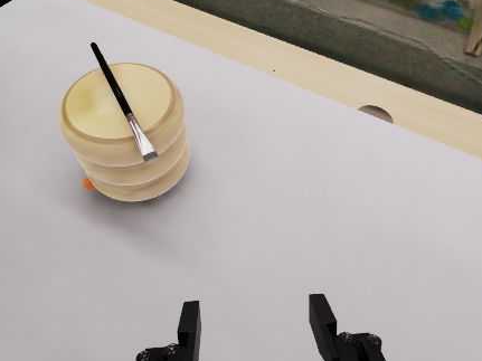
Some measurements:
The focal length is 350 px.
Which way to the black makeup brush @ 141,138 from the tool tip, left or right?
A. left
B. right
A. left

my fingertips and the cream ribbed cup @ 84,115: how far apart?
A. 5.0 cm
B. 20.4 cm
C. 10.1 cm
B. 20.4 cm

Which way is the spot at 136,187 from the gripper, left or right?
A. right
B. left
B. left

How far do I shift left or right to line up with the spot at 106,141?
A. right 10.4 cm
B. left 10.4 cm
B. left 10.4 cm

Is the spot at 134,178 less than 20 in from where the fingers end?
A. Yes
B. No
A. Yes

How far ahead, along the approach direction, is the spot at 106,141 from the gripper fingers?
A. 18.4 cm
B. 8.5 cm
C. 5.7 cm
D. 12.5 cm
D. 12.5 cm

